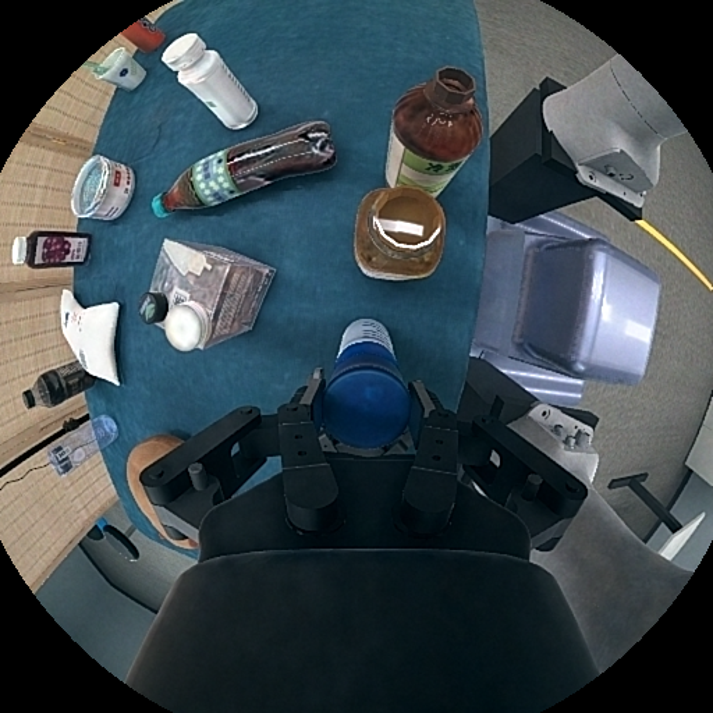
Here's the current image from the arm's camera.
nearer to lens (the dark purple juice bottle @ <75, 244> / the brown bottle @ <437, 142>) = The brown bottle
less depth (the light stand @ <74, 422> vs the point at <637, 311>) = The point at <637, 311>
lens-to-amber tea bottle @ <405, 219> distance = 14.0 cm
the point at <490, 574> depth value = 2.1 cm
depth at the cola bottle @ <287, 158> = 22.5 cm
